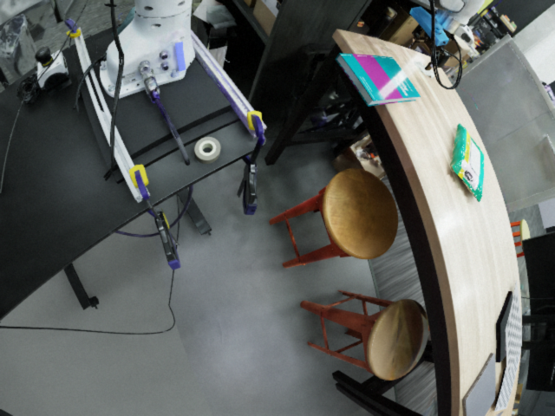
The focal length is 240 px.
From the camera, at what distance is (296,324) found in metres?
1.260

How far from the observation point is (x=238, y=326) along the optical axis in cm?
116.9

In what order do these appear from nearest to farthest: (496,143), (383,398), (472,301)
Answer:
(472,301), (383,398), (496,143)

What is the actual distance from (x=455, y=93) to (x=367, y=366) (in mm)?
1178

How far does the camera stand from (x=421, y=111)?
0.584 m

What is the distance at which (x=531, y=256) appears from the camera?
100.1 cm

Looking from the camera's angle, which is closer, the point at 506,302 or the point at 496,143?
the point at 506,302

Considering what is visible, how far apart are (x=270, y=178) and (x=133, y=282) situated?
0.994 metres

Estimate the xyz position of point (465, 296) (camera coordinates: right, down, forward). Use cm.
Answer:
(49.5, 23.5, 46.5)

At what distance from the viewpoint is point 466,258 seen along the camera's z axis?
1.629 ft

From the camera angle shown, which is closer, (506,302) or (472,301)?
(472,301)

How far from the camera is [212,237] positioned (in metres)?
1.252

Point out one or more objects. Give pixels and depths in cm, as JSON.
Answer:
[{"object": "gray laptop", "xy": [476, 391], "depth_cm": 39.7}, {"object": "wooden stool", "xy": [354, 229], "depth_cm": 76.9}, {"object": "checkerboard sheet", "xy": [511, 336], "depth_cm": 49.2}]

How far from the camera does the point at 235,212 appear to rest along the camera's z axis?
1324mm

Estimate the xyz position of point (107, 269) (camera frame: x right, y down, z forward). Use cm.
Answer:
(-91.5, 32.8, 103.3)

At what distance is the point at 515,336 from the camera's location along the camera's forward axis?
0.505 m

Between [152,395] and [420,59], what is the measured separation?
2079mm

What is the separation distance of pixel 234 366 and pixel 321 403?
2.119 feet
